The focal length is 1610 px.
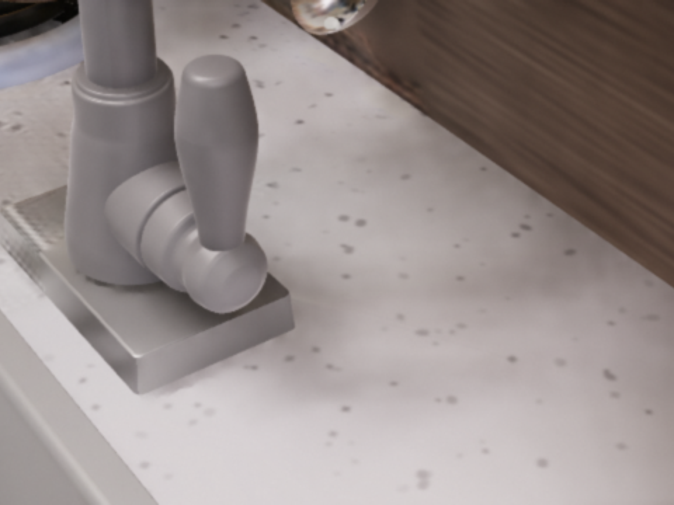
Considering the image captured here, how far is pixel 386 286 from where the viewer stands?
499 millimetres

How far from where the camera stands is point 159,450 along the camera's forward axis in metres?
0.439

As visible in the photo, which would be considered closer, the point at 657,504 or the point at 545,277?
the point at 657,504

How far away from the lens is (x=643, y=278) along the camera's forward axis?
1.648 ft

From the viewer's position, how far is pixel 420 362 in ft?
1.540

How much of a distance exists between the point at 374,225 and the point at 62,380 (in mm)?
120

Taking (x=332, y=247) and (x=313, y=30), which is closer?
(x=332, y=247)

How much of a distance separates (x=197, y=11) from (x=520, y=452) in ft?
0.906

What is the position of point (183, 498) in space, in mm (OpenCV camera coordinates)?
(-41, 65, 424)

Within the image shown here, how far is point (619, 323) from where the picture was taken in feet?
1.589

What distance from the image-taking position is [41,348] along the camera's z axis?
1.556 feet

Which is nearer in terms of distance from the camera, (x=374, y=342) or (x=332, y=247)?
(x=374, y=342)

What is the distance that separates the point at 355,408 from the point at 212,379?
0.043m

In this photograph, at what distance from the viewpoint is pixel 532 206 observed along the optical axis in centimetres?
53.4

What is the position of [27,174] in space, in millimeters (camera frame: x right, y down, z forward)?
(-106, -27, 549)

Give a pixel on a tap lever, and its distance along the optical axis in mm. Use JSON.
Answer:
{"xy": [218, 152], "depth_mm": 409}

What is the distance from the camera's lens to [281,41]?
62.5cm

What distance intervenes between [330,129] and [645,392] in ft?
0.548
